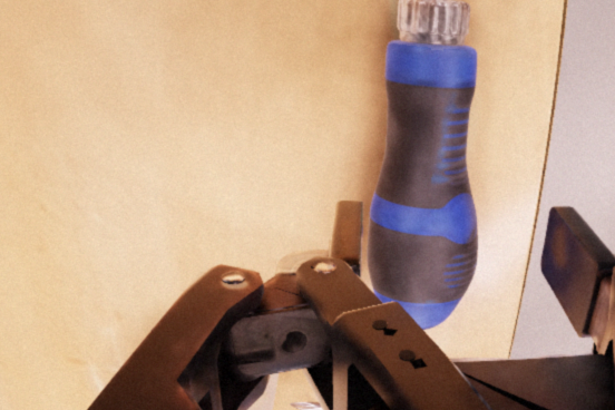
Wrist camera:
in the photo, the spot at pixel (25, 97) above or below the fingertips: above
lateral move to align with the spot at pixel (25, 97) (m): 0.174 to the left
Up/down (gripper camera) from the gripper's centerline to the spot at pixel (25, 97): up
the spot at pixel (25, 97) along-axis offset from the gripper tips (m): 0.067
